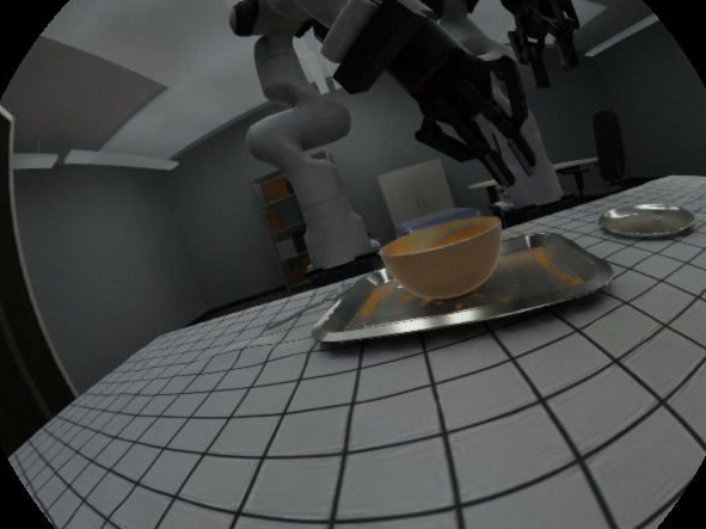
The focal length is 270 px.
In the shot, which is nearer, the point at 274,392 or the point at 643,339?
the point at 643,339

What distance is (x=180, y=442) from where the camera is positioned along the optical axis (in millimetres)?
138

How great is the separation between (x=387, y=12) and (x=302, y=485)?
0.284m

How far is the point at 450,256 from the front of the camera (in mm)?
187

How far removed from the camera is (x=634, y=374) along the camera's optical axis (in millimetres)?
69

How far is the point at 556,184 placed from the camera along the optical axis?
1.600 ft

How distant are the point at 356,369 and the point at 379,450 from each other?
0.264 feet

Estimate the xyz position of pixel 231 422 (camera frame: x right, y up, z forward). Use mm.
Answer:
(-86, -110, 155)

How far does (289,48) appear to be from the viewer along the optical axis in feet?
1.666

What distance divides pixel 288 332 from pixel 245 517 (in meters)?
0.227

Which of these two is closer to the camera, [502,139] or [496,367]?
[496,367]

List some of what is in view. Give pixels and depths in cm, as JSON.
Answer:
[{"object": "silver dish", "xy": [643, 226], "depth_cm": 19.0}, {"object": "silver rectangular tray", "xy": [553, 277], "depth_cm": 18.9}]

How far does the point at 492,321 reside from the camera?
0.176 m

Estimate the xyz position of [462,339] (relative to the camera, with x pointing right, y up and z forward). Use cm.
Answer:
(7.5, -5.1, 17.1)

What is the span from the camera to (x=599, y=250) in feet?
0.646

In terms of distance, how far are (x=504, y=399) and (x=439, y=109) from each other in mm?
233

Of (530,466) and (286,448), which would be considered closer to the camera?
(530,466)

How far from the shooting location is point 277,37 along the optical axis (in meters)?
0.480
